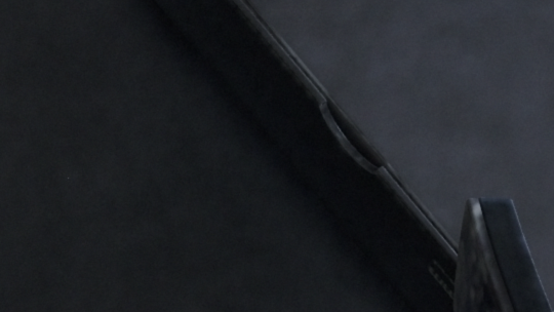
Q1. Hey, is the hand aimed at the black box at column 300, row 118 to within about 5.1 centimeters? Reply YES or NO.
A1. YES

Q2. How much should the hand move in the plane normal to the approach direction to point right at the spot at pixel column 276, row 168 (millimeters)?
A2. Move the gripper 13 millimeters right and 71 millimeters down.

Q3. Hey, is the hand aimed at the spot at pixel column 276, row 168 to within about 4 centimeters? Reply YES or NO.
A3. NO

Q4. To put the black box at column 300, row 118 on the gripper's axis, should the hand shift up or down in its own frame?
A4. It's down in the gripper's frame.

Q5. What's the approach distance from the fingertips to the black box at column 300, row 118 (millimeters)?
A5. 96 millimeters more.

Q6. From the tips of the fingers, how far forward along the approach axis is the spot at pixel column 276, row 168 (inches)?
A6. I'd say 5.2 inches.

